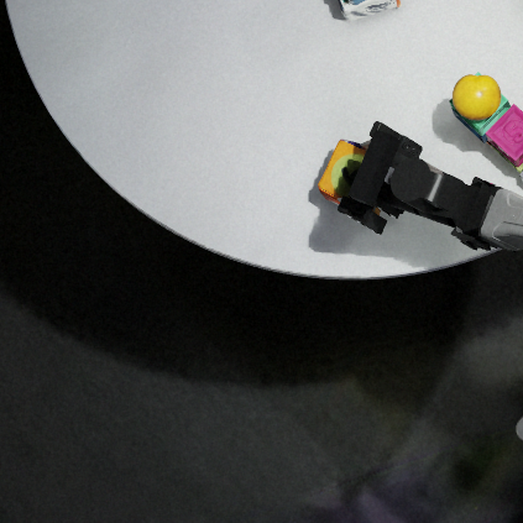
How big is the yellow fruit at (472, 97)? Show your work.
True span ≈ 6.2 cm
Edge pixels: (452, 97), (501, 97)
Apparent span = 501 − 452 = 49 px
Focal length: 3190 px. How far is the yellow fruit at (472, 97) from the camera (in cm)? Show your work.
Depth = focal length × true span / apparent span = 3190 × 6.2 / 49 = 403.6 cm
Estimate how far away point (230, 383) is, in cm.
498.5
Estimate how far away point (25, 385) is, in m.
5.044
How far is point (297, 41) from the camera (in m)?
4.299
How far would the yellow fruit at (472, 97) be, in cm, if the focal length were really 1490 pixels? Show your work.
Depth = focal length × true span / apparent span = 1490 × 6.2 / 49 = 188.5 cm
